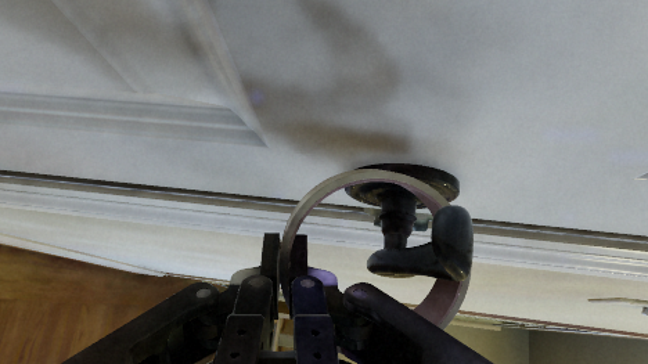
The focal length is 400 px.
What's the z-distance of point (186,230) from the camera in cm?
48.2 centimetres
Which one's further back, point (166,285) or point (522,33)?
point (166,285)
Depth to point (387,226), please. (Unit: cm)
22.5 centimetres
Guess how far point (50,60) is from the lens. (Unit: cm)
14.9 centimetres
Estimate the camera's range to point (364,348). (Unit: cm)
14.8 centimetres
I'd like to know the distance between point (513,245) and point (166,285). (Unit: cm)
195.1 centimetres
